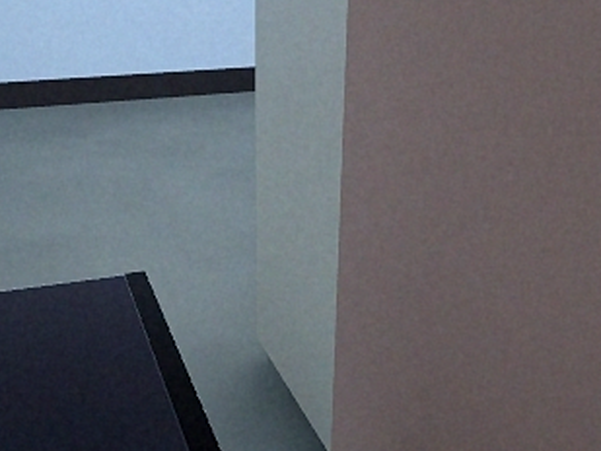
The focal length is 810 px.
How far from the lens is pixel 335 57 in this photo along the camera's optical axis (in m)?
0.909

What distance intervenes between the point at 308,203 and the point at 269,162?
162 mm

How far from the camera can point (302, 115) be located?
1.032 meters

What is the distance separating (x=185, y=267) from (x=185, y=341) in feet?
1.012

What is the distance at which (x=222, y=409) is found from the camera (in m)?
1.240

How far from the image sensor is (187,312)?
1.526 meters

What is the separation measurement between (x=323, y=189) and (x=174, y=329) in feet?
1.926

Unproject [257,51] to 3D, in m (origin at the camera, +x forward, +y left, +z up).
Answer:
(1.178, 0.063, 0.254)

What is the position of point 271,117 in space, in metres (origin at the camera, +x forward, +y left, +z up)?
(1.154, 0.042, 0.154)

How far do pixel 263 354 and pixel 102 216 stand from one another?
0.757m

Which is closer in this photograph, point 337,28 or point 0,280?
point 337,28

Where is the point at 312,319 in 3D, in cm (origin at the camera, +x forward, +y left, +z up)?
(108.9, -1.5, -12.7)

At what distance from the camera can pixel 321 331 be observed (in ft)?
3.472

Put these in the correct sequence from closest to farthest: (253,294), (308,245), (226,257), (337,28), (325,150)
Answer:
(337,28), (325,150), (308,245), (253,294), (226,257)

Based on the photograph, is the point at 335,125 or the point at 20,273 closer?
the point at 335,125

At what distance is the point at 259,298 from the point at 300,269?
0.761ft

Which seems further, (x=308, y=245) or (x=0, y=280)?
(x=0, y=280)

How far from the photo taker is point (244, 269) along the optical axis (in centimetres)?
170.6

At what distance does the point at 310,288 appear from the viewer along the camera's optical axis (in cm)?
108.2

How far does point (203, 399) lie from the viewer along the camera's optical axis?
126.3 cm

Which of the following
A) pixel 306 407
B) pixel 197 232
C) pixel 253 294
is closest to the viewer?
pixel 306 407

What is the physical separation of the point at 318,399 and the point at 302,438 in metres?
0.105

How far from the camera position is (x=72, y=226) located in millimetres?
1908
